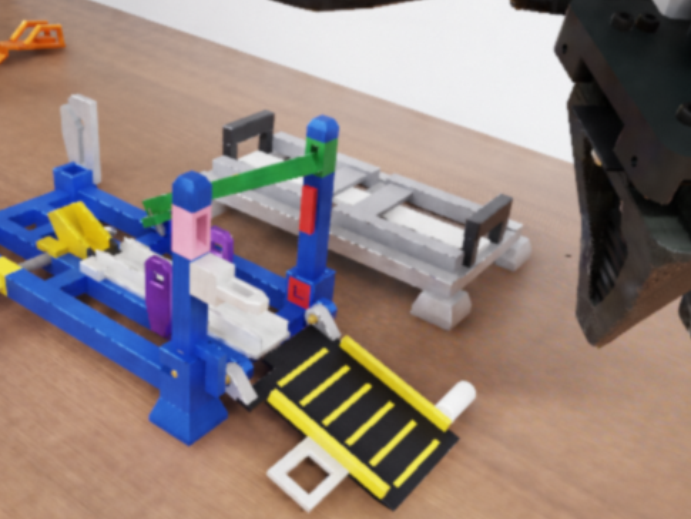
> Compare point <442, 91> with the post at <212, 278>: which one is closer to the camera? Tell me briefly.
Pretty sure it's the post at <212, 278>.
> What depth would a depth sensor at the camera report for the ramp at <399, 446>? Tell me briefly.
Approximately 16.0 inches.
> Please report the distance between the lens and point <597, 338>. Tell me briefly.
I'd say 10.0 inches.
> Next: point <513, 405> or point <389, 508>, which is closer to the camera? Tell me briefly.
That would be point <389, 508>.
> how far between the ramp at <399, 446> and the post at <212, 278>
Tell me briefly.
Around 5.1 inches.
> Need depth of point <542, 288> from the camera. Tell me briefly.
Somewhere near 22.3 inches.
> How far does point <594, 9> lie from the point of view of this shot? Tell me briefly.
I'd say 8.3 inches.
